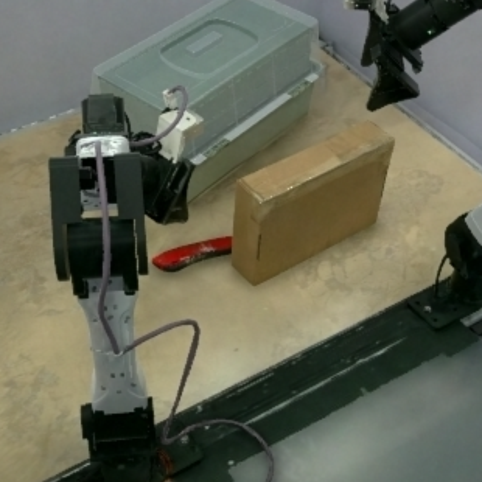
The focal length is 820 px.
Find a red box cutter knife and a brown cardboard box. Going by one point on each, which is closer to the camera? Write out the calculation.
Red box cutter knife: at (215, 247), depth: about 133.9 cm
Brown cardboard box: at (288, 207), depth: about 121.7 cm
Comparison: 121.7 < 133.9
Closer to the camera: brown cardboard box
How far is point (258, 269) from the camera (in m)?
1.278
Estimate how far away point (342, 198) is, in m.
1.295
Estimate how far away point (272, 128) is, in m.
1.525
